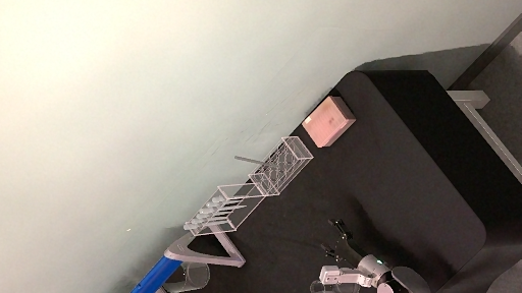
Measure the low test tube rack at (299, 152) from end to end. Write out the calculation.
Physical size ≈ 17.3 cm
Opposite edges: (259, 189), (302, 142)
Size in pixels = √((302 - 259)² + (189 - 142)²) = 64 px
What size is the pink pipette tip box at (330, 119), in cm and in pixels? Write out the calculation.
Physical size ≈ 12.6 cm
Opposite edges: (312, 138), (345, 104)
Size in pixels = √((345 - 312)² + (138 - 104)²) = 47 px
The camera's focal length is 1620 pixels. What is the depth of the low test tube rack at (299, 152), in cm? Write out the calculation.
Distance = focal length · physical size / size in pixels = 1620 · 17.3 / 64 = 437.9 cm
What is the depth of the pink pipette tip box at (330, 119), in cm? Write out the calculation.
Distance = focal length · physical size / size in pixels = 1620 · 12.6 / 47 = 434.3 cm
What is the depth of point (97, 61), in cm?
341.4
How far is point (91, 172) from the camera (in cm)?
383.9
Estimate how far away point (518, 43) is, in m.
4.80
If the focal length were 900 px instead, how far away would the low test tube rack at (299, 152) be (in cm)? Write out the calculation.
Distance = focal length · physical size / size in pixels = 900 · 17.3 / 64 = 243.3 cm
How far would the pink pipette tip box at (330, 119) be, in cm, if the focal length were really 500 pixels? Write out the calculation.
Distance = focal length · physical size / size in pixels = 500 · 12.6 / 47 = 134.0 cm
